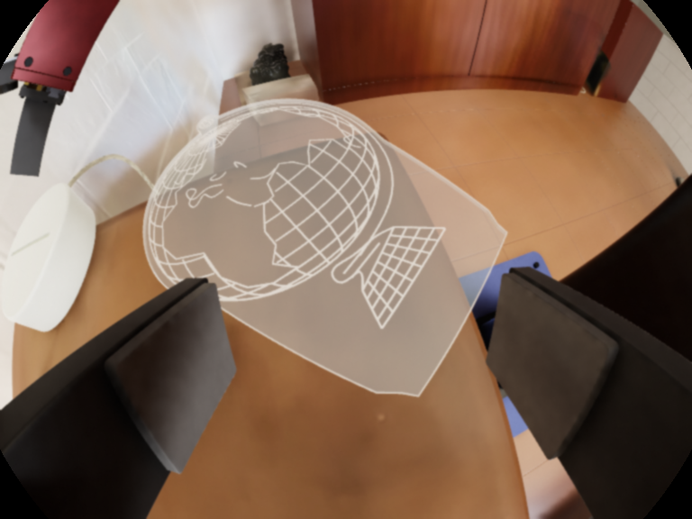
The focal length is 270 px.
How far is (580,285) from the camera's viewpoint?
0.25 metres

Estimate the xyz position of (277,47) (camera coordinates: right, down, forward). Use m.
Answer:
(-0.319, -0.994, 0.976)

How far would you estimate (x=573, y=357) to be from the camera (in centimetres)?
3.2

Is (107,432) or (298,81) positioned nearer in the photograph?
(107,432)

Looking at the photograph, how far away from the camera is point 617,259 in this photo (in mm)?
187

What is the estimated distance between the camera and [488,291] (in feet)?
1.98

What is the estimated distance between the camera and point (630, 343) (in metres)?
0.02

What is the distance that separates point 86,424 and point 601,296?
1.274 feet

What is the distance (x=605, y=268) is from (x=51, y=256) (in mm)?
469

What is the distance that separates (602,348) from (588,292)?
335 mm

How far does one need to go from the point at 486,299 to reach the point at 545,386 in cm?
63.7

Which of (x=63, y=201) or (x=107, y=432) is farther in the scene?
(x=63, y=201)

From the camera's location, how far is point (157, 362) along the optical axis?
3.6 centimetres

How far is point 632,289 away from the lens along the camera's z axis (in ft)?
0.55

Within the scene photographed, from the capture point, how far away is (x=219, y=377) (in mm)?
57

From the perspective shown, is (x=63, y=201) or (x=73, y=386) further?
(x=63, y=201)

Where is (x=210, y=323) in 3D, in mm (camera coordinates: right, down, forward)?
(-31, 15, 56)
